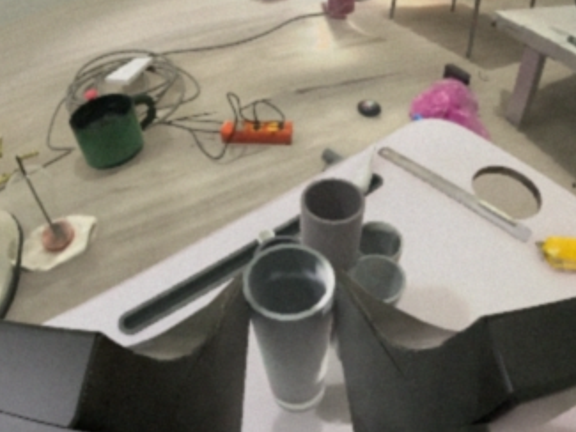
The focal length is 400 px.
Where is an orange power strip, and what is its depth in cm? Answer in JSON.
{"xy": [243, 128], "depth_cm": 88.8}
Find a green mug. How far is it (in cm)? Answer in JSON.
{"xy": [107, 147], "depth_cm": 79.2}
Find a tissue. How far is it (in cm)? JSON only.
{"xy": [80, 223], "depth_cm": 71.1}
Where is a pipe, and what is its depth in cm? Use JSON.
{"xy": [303, 323], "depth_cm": 12.5}
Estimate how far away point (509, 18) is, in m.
0.797
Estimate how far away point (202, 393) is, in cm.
7.3
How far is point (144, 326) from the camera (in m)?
0.287
